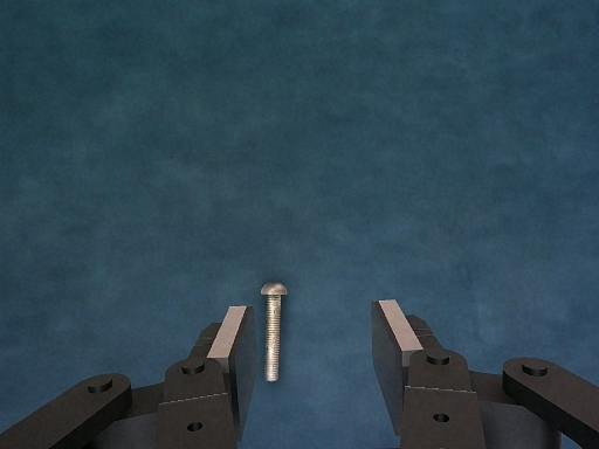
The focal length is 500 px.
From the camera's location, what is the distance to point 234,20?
0.34 metres

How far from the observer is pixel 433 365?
0.351 feet

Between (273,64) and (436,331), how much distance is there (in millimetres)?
195

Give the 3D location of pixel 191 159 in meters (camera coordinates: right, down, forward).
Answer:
(-0.068, -0.041, 0.317)

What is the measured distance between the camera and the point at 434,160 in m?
0.31

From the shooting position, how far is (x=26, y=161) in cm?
32.1

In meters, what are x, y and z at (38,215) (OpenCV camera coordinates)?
(-0.162, -0.005, 0.313)

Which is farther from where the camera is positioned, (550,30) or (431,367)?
(550,30)

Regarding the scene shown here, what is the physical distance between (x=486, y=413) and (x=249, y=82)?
10.59 inches

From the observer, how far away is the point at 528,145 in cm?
31.1

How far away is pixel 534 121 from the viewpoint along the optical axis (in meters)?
0.31

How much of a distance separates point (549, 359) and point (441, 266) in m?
0.08

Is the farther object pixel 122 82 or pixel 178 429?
pixel 122 82

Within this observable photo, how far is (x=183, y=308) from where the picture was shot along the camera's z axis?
0.30 m

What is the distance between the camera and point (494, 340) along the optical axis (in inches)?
11.31

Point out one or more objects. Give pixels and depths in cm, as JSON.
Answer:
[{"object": "metal screw", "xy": [274, 316], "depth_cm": 28.4}]

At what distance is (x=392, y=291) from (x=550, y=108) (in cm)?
15.3

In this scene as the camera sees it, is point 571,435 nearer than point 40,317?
Yes
